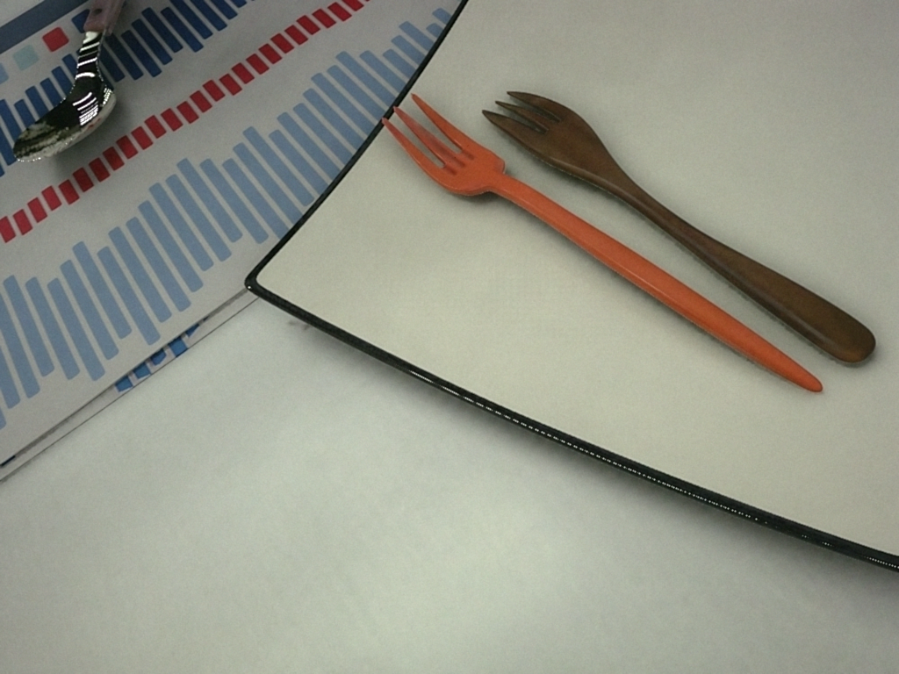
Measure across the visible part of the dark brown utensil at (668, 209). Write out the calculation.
Physical span ≈ 15.3 cm
Opposite edges: (508, 102), (874, 349)
Span in pixels = √((874 - 508)² + (349 - 102)²) = 442 px
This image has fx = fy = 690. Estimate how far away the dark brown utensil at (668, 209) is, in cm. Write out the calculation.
Distance = focal length · physical span / span in pixels = 690 · 15.3 / 442 = 23.9 cm
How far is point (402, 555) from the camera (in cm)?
21.6
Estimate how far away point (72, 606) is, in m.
0.230
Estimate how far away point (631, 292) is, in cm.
23.1
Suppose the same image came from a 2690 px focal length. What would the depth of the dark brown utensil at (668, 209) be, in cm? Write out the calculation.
Distance = focal length · physical span / span in pixels = 2690 · 15.3 / 442 = 93.1 cm
